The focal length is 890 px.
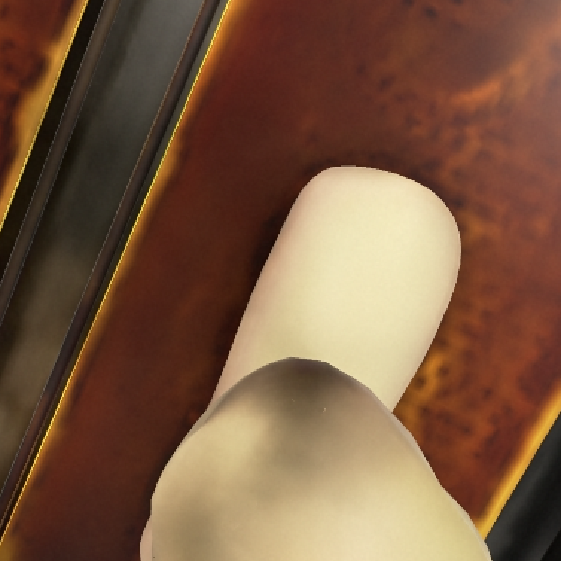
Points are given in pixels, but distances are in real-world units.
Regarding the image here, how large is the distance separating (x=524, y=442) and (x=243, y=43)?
0.09m

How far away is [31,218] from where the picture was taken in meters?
0.15

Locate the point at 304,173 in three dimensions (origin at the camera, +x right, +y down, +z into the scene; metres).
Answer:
(0.004, -0.019, 0.156)

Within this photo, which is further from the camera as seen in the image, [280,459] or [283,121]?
[283,121]

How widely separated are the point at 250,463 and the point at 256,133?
8.5 cm

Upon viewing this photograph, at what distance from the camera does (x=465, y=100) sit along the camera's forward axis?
0.15 metres

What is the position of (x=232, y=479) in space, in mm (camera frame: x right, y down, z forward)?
(-4, 17, 78)

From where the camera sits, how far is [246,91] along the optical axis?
0.485 feet

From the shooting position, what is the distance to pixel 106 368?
0.527ft

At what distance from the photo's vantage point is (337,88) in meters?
0.15

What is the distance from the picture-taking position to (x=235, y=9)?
0.464 feet

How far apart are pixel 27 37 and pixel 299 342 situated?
0.07 m

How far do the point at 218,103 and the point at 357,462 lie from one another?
84mm

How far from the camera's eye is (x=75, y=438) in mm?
165

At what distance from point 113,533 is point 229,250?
0.06 m

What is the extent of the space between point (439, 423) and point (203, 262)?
0.06 metres

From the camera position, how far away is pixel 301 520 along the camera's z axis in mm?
75

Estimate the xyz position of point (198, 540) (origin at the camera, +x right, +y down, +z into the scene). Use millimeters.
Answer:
(-7, 23, 79)

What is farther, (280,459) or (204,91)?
(204,91)

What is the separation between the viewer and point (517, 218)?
160 mm
